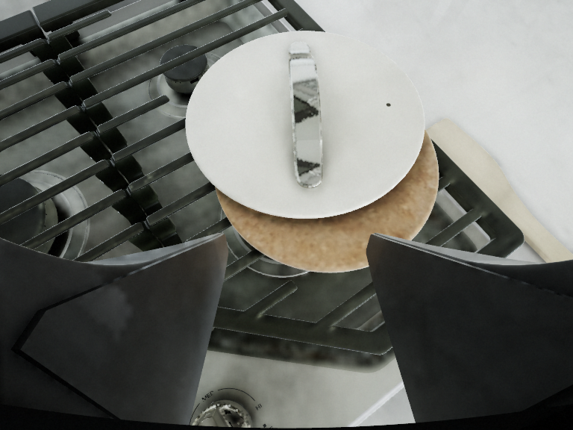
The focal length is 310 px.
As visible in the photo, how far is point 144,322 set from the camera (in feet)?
0.193

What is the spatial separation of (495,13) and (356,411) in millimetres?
484

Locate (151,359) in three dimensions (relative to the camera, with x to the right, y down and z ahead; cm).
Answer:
(-2.7, 2.9, 6.2)

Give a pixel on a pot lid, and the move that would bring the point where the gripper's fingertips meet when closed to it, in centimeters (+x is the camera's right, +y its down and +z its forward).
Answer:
(294, 109), offset (0.1, -8.9, 10.3)

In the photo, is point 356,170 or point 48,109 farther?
point 48,109

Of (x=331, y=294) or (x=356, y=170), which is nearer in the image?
(x=356, y=170)

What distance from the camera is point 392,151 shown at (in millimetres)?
244

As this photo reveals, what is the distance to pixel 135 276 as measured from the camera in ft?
0.180

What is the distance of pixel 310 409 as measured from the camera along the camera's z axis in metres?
0.231

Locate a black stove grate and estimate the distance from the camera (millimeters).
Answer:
[62, 89], 298 millimeters

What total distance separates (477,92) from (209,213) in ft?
1.066

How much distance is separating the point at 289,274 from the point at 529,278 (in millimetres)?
254

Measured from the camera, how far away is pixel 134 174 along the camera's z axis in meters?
0.289

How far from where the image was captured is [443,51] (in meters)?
0.373

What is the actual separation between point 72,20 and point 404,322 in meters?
0.443

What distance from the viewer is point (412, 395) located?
88 mm

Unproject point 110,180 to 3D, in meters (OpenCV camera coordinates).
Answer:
(-0.157, -0.031, 0.279)

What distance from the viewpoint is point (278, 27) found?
37.9 centimetres

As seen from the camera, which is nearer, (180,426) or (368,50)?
(180,426)
